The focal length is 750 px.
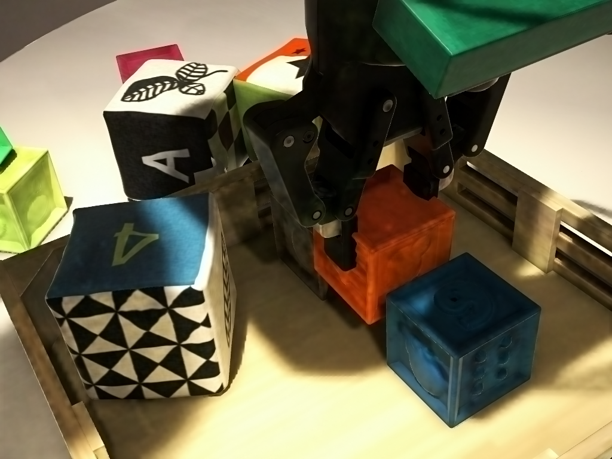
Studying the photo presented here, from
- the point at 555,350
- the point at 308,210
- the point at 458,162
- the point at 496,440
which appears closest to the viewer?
the point at 308,210

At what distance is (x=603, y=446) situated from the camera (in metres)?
0.305

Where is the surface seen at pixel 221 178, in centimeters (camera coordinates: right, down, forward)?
(-5.4, -3.3, 48.3)

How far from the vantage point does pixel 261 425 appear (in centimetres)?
38.6

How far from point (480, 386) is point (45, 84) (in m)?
0.543

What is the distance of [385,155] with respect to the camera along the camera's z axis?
534 mm

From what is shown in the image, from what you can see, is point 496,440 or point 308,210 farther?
point 496,440

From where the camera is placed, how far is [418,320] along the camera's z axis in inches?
14.32

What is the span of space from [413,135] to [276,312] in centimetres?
14.8

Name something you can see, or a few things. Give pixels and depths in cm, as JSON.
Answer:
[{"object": "square toy", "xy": [164, 295], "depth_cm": 36.0}, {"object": "dark blue block", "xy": [490, 333], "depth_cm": 35.3}]

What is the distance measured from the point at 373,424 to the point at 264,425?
0.182 feet

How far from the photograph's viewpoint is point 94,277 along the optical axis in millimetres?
366

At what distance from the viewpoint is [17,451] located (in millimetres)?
393

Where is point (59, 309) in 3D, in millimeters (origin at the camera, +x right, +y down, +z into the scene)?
(-119, 38, 362)

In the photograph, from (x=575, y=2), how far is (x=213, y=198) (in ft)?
0.764

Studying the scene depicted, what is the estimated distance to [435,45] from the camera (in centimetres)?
21.3

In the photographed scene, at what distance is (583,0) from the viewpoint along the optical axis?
232 mm

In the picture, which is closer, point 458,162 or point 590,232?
point 590,232
